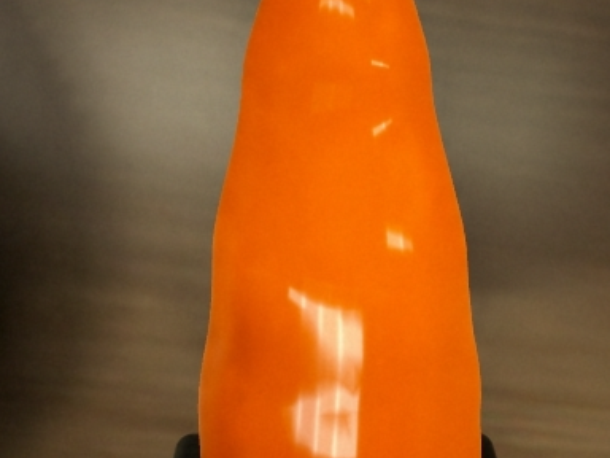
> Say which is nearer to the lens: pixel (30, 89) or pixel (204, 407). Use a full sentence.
In this photo, of pixel (30, 89) and pixel (204, 407), the one closer to the camera is pixel (204, 407).
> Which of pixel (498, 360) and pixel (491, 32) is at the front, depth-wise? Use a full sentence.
Between pixel (498, 360) and pixel (491, 32), the lens is nearest to pixel (491, 32).
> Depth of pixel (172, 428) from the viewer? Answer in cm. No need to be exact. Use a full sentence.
As far as I can tell, pixel (172, 428) is 15 cm from the camera.
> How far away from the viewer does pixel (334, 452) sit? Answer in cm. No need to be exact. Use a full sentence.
As far as I can tell, pixel (334, 452) is 7 cm from the camera.
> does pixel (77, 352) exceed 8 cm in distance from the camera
yep
